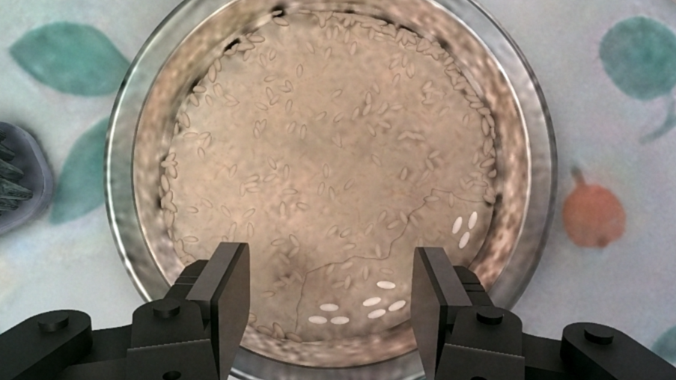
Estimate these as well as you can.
How long would a straight line from the steel bowl at (132,173) to point (317,222) be?
(a) 0.5 in
(b) 2.3 in
(c) 4.8 in
(d) 1.1 in

b

Tell me the distance between the camera and the steel bowl at (132,173).
(a) 17.4 in
(b) 4.4 in
(c) 7.0 in
(d) 11.0 in

c

How much is the distance from point (466,310) to point (448,275) in inches?

0.8 in

Is point (641,212) nearer to the camera than point (448,275), or the other way round?
(a) point (448,275)
(b) point (641,212)

a

Depth to point (221,102), please.
(a) 28.6 in
(b) 18.4 in
(c) 11.9 in
(d) 7.6 in

d

Q: distance between point (641,212) and point (244,58)?
(a) 3.0 in
(b) 5.9 in

b

